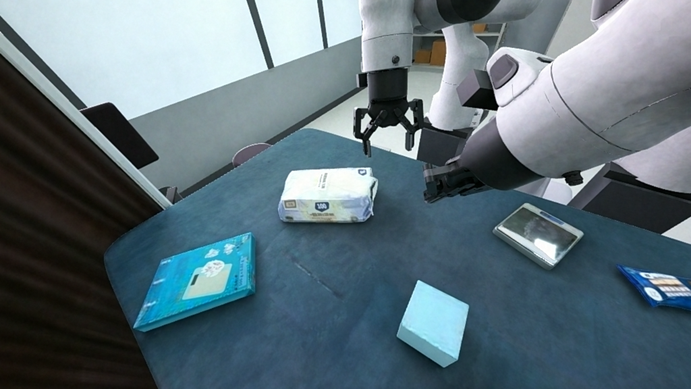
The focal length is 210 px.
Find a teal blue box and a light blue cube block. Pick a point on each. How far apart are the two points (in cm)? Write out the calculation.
Teal blue box: at (225, 275), depth ≈ 39.8 cm
Light blue cube block: at (433, 331), depth ≈ 26.9 cm
Gap in the image plane ≈ 34.3 cm
Depth gap = 39.8 - 26.9 = 12.9 cm
Distance = sqrt(gap in the image plane^2 + depth gap^2) = sqrt(34.3^2 + 12.9^2) = 36.6 cm
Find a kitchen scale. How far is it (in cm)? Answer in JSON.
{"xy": [559, 238], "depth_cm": 39.6}
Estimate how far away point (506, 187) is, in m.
0.21
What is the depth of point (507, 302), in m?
0.34
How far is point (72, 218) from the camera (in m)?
0.46
